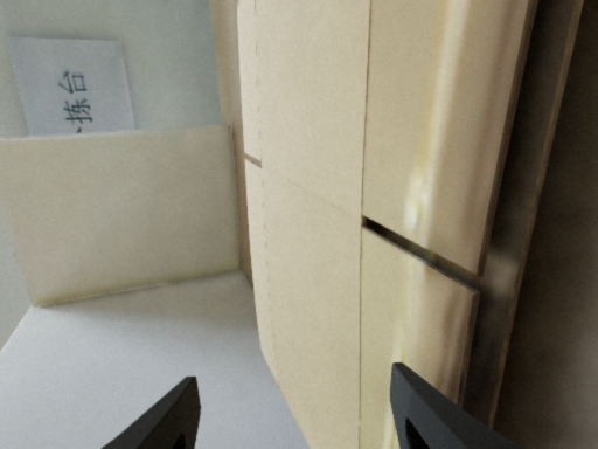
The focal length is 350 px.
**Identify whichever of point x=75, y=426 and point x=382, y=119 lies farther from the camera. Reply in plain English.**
Seen from the camera, of point x=75, y=426 and point x=382, y=119 the further one is point x=75, y=426.

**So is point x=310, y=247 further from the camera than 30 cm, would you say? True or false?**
false

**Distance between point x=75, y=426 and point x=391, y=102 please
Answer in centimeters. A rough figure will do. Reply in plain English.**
The actual distance between point x=75, y=426 and point x=391, y=102 is close to 48 cm.

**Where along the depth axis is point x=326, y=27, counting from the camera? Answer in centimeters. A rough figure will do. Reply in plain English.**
Point x=326, y=27 has a depth from the camera of 14 cm.

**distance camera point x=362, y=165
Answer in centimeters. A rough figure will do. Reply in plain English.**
The distance between the lens and point x=362, y=165 is 13 cm.

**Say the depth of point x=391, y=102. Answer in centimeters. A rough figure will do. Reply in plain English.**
Relative to the camera, point x=391, y=102 sits at a depth of 11 cm.

